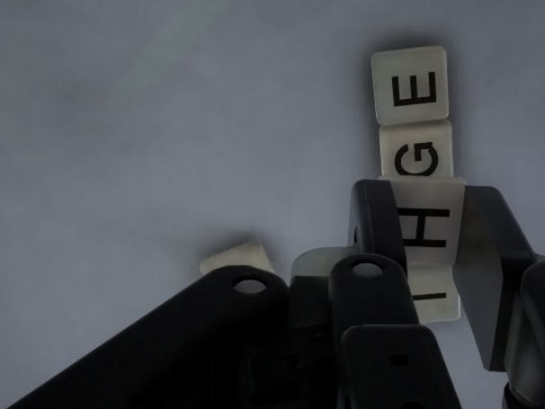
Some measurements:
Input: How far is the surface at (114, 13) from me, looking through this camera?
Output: 21.0 centimetres
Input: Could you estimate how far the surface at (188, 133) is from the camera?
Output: 22.2 centimetres
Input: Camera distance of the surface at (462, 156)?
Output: 22.1 centimetres
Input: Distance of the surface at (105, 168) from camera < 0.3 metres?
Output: Yep
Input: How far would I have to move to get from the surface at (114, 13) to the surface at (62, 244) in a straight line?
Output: 6.9 centimetres
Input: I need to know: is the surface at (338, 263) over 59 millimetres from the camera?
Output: Yep
